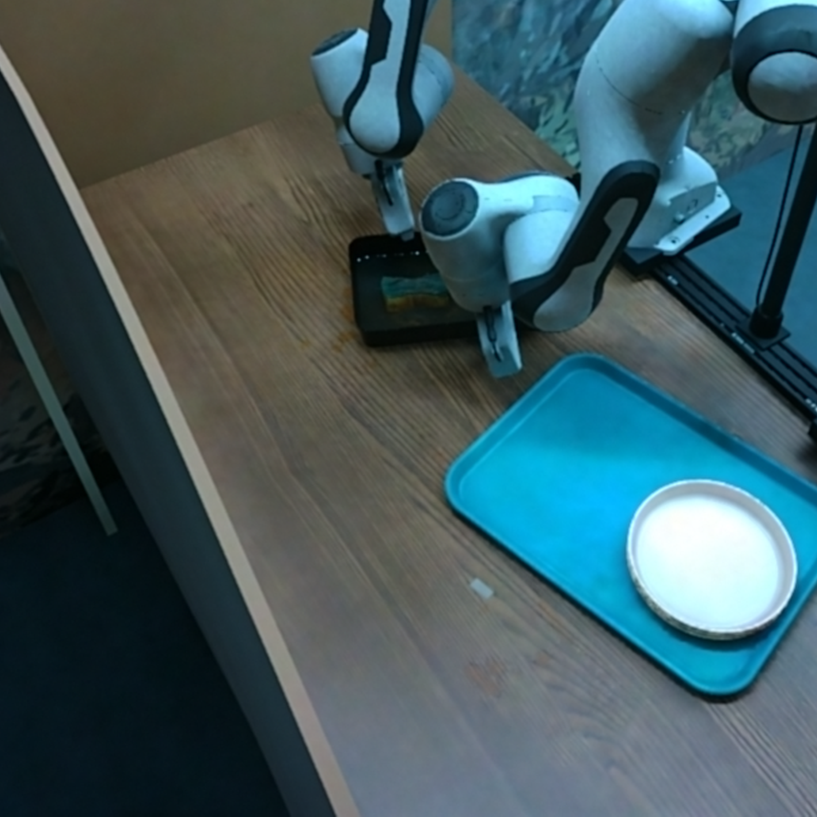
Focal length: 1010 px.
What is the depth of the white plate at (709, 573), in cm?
112.0
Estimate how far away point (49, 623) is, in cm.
184.4
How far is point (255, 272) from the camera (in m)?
1.456
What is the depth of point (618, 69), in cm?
89.6
